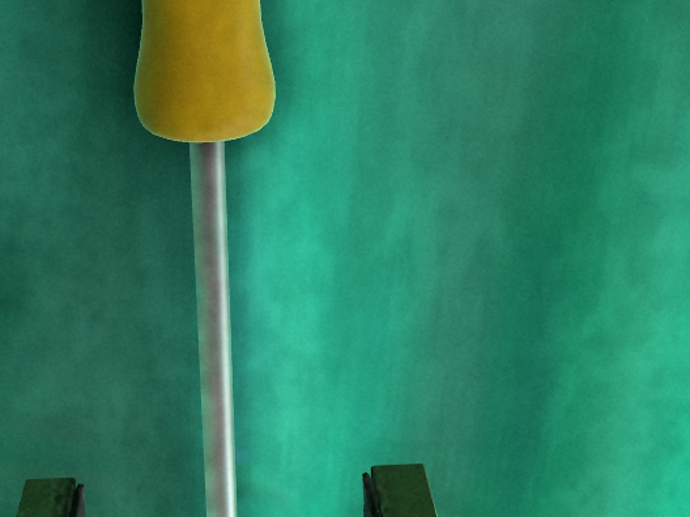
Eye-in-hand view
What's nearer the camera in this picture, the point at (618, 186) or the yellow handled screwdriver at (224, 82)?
the yellow handled screwdriver at (224, 82)

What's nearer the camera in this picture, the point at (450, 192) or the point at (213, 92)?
the point at (213, 92)

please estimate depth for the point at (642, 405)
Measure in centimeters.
21.4 centimeters

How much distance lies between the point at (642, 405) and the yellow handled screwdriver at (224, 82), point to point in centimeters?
10.8 centimeters

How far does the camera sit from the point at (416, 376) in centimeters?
20.5 centimeters

